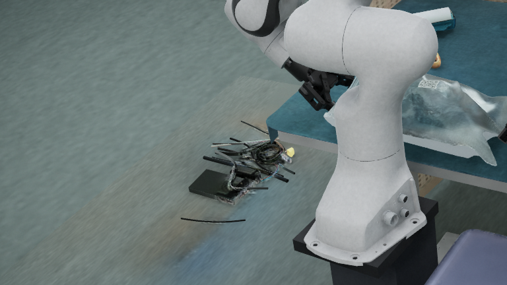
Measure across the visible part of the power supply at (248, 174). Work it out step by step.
Actual size ≈ 8.5 cm
Endpoints: (236, 172), (261, 178)
Apparent size = √((261 − 236)² + (178 − 172)²) = 26 px
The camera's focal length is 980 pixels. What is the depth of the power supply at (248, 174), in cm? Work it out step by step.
Depth = focal length × actual size / apparent size = 980 × 8.5 / 26 = 320.4 cm
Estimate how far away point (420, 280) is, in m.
1.764
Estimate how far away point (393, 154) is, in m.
1.617
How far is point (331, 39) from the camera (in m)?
1.522
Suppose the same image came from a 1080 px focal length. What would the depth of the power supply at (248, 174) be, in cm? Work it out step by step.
Depth = focal length × actual size / apparent size = 1080 × 8.5 / 26 = 353.1 cm
